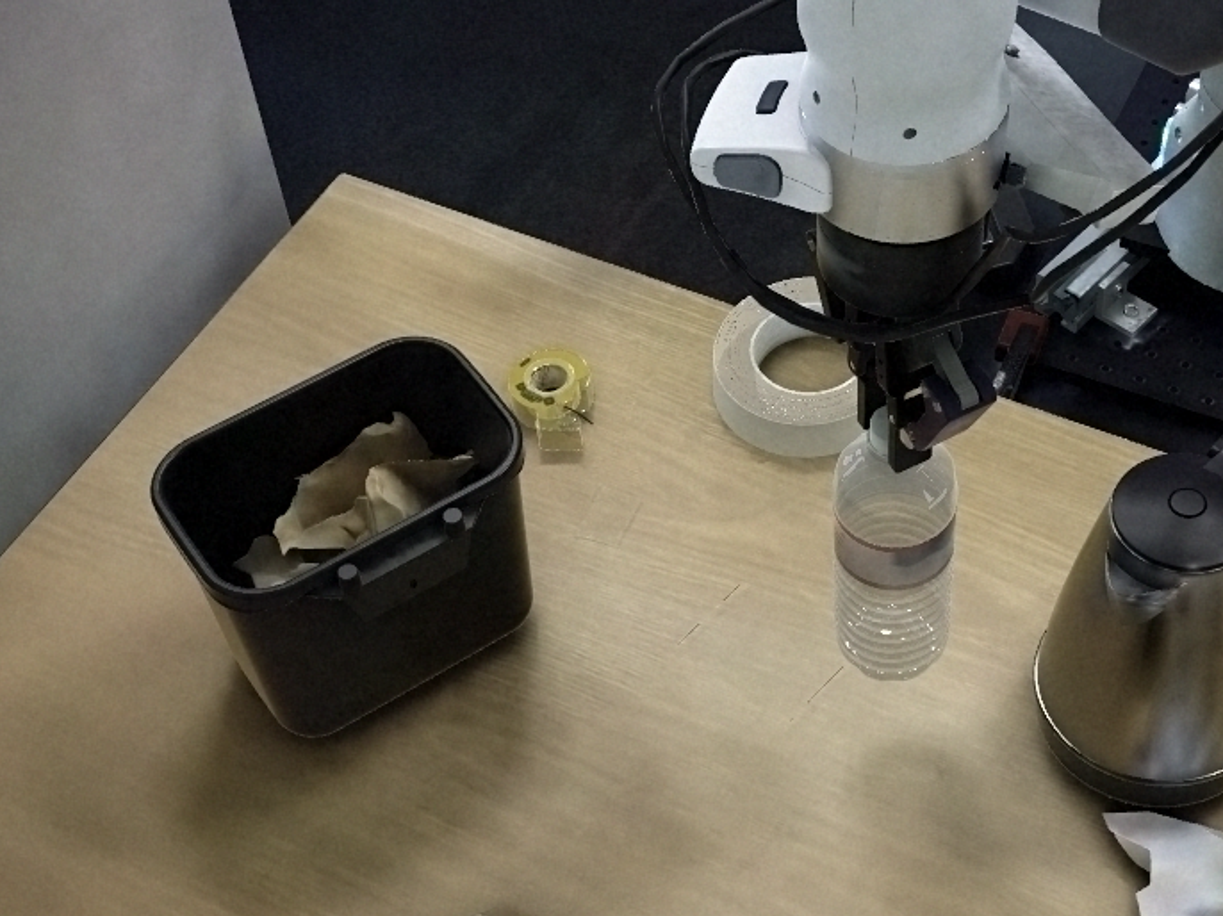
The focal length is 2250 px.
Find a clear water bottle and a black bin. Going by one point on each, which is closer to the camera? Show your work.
Clear water bottle: at (890, 514), depth ≈ 112.0 cm
Black bin: at (320, 658), depth ≈ 124.1 cm
Compare the depths: 112.0 < 124.1
Answer: clear water bottle
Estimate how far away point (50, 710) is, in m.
1.33
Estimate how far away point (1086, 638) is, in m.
1.21
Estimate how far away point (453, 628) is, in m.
1.30
